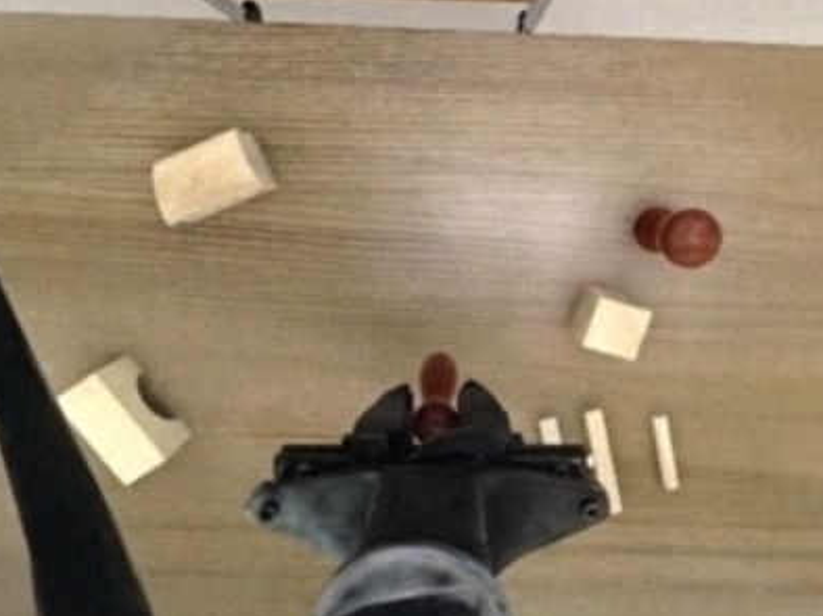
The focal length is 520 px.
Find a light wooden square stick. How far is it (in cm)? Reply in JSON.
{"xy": [592, 414], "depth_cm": 30.1}
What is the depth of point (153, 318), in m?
0.300
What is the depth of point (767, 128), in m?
0.280
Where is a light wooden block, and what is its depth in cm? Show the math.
Pixel: (241, 159)
Opposite edges: (156, 199), (261, 154)
Apparent span = √((261 - 156)² + (199 - 154)²) = 114 px
True span ≈ 5.5 cm
Depth = focal length × true span / apparent span = 520 × 5.5 / 114 = 25.1 cm
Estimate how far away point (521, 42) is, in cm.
27.1
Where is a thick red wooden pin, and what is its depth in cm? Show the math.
Pixel: (656, 224)
Opposite edges: (675, 264), (679, 211)
Apparent span = √((679 - 675)² + (264 - 211)²) = 53 px
True span ≈ 2.5 cm
Depth = focal length × true span / apparent span = 520 × 2.5 / 53 = 24.5 cm
